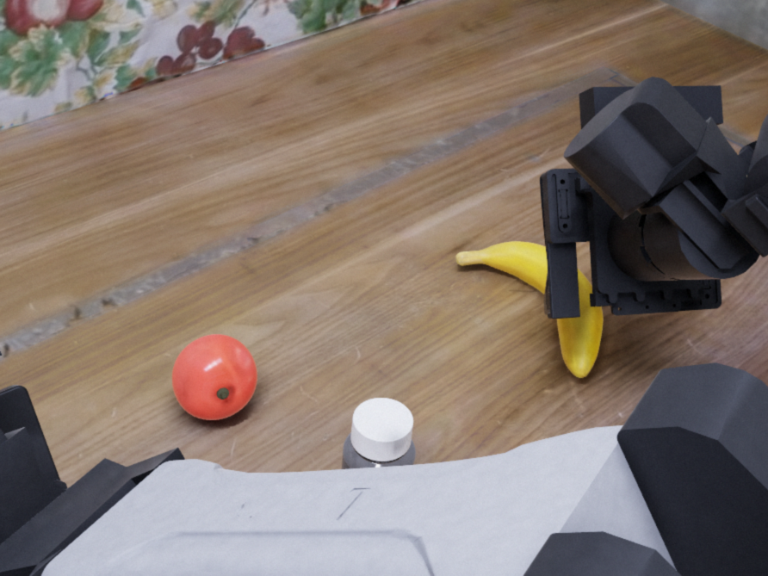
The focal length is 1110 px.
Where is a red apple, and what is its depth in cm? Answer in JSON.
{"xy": [200, 375], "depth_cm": 73.2}
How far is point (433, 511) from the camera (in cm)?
25.6
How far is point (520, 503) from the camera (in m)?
0.24
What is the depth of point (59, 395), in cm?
77.0
